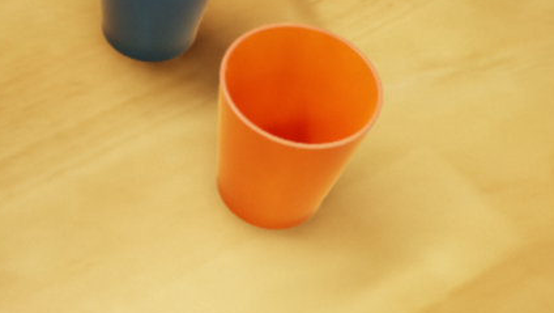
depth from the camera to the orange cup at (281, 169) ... 48.0 cm
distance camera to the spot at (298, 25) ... 50.7 cm
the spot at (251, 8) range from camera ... 62.8 cm
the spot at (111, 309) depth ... 48.8 cm
